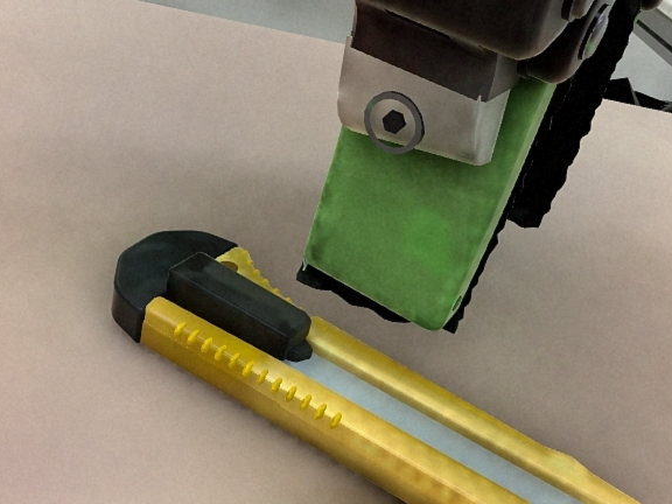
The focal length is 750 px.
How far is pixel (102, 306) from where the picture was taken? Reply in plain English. I'd say 0.176 meters.
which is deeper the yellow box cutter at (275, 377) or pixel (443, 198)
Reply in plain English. I'd go with the yellow box cutter at (275, 377).
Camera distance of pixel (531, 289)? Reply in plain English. Pixel (531, 289) sits about 0.225 meters away.
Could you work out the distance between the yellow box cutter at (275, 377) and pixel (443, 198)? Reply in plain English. 0.074 meters
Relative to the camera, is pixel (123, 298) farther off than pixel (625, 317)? Nope
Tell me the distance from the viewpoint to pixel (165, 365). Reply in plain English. Around 0.164 meters.
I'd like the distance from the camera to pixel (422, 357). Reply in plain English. Close to 0.187 meters.
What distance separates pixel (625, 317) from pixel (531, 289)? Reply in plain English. Estimated: 0.029 meters.
